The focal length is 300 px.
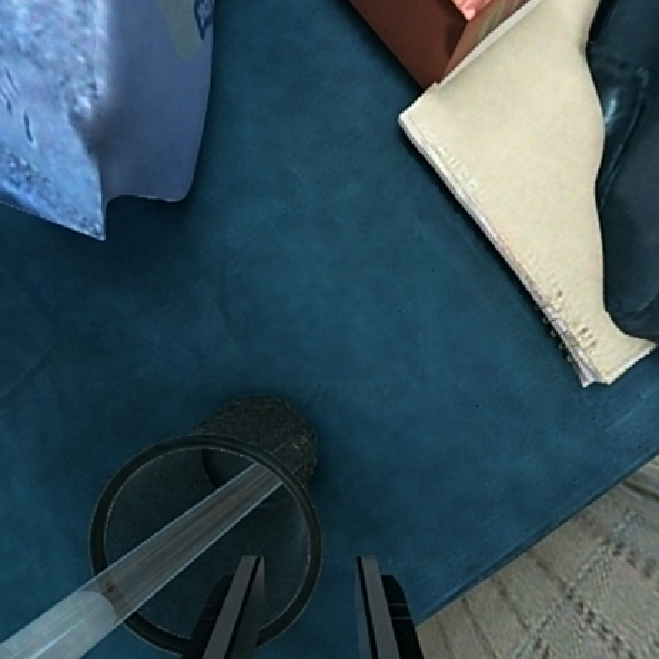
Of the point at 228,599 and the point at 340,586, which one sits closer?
the point at 228,599

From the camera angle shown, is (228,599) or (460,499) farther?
(460,499)

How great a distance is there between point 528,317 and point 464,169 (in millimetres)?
107

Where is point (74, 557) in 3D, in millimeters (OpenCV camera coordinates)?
(-188, 168, 207)

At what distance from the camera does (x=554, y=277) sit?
0.194 meters

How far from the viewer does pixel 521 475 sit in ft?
0.683

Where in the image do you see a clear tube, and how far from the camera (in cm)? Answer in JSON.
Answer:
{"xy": [83, 615], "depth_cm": 9.2}

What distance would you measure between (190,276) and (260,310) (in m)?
0.053

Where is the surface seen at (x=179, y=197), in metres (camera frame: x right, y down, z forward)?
(-0.093, -0.080, 0.186)

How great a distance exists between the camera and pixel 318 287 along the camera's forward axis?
0.206 meters

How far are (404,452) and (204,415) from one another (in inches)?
5.68

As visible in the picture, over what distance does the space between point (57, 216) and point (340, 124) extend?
0.554ft

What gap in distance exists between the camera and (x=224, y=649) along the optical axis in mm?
68

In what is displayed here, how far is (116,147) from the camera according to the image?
4.95 inches

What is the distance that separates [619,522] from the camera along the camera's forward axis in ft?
0.794

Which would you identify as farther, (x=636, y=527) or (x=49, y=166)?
(x=636, y=527)

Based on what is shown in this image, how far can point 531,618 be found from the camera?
282 mm

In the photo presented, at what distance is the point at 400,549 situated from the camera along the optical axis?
0.684 ft
